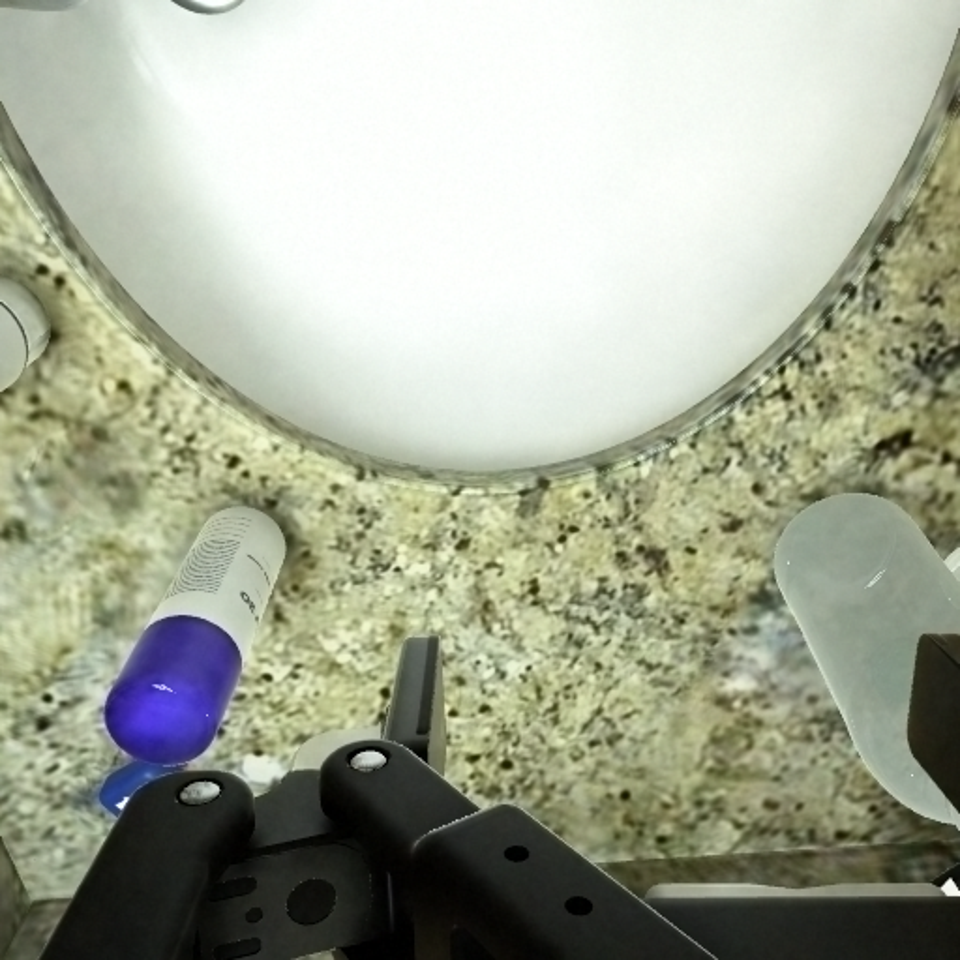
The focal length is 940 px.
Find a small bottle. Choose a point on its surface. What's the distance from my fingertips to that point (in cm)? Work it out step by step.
Where the fingertips would meet: at (666, 657), depth ~ 17.0 cm
Small bottle: at (235, 563), depth ~ 35.5 cm
Forward = object depth - fingertip depth = 35.5 - 17.0 = 18.5 cm
Right of the fingertips ~ -12.6 cm
Down from the fingertips ~ -0.1 cm
Distance = sqrt(forward**2 + right**2 + down**2) = sqrt(18.5**2 + (-12.6)**2 + (-0.1)**2) = 22.4 cm
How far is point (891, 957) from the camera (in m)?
0.085
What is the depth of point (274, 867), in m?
0.107
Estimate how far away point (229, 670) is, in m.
0.314
